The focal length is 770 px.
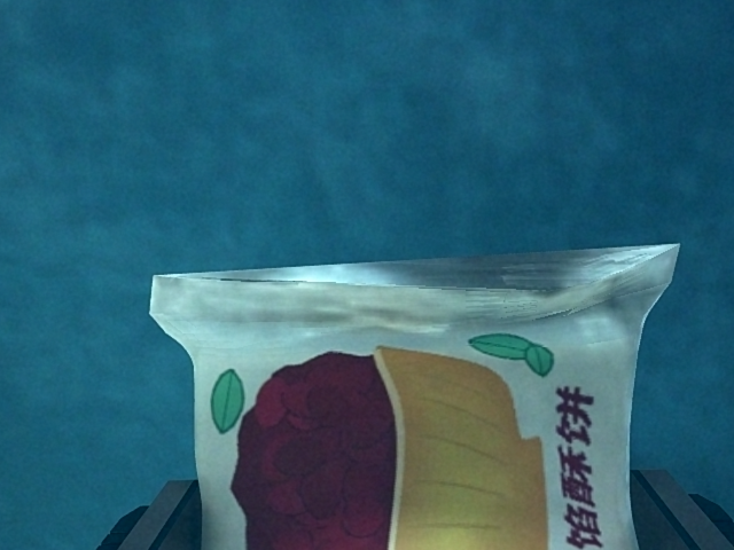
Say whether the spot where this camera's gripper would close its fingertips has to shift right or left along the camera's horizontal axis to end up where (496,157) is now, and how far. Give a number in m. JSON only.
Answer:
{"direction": "right", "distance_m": 0.038}

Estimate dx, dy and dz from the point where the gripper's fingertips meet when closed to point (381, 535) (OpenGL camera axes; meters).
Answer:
(-0.007, -0.001, 0.013)

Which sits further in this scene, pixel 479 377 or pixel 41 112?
pixel 41 112

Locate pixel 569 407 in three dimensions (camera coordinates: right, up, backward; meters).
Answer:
(0.035, -0.023, -0.133)

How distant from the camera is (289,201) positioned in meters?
0.29

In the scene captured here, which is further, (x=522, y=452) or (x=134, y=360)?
(x=134, y=360)

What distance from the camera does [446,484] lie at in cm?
13.6

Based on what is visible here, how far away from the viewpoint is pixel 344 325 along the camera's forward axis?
0.474 feet

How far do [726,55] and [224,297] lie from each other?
21.0 centimetres

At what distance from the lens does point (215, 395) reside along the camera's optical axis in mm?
142

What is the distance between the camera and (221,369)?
0.464ft

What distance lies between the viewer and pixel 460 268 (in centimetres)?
13.5

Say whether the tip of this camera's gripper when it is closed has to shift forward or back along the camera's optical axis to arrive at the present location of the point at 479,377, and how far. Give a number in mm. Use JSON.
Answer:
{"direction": "back", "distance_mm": 20}

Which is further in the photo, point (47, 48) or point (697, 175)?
point (47, 48)

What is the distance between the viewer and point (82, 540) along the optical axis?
0.33 m

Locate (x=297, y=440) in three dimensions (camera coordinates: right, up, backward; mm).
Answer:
(-12, -30, -138)

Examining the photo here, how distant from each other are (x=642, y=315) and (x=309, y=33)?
192mm

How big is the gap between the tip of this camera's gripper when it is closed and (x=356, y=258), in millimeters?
150

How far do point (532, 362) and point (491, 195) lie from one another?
0.520ft

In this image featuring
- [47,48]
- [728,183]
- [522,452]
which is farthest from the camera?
[47,48]

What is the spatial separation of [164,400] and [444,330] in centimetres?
20.3

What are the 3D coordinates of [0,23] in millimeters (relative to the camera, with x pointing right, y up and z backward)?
(-142, 97, -296)

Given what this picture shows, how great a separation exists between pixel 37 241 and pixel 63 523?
122 mm

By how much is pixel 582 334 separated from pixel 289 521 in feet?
0.20

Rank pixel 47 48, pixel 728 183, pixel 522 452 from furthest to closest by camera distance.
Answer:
1. pixel 47 48
2. pixel 728 183
3. pixel 522 452

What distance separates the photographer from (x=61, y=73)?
29.6 centimetres

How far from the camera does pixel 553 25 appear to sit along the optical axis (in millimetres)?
271
